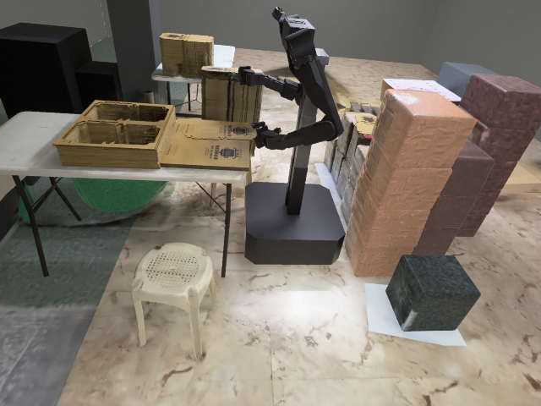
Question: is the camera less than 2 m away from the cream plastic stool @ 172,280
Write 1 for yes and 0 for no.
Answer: 1

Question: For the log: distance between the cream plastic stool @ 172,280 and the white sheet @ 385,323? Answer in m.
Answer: Approximately 1.17 m

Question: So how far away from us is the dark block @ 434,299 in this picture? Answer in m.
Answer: Approximately 1.63 m

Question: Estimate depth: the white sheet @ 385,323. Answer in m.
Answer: Approximately 1.83 m

